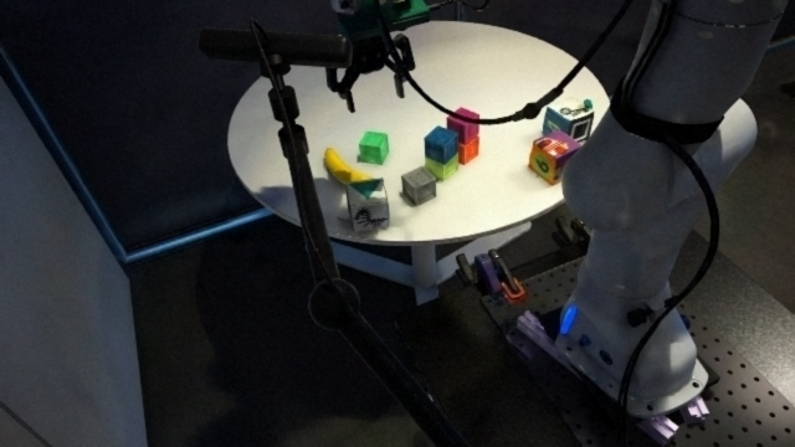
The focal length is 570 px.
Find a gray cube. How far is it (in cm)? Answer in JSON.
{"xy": [424, 189], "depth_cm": 121.4}
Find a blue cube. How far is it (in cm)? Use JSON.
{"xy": [441, 152], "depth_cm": 122.5}
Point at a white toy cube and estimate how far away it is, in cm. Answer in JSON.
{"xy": [373, 209], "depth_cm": 114.1}
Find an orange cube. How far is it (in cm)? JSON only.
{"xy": [471, 150], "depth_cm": 131.3}
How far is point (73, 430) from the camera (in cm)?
119.9
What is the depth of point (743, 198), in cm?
222.2
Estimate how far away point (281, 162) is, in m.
1.377
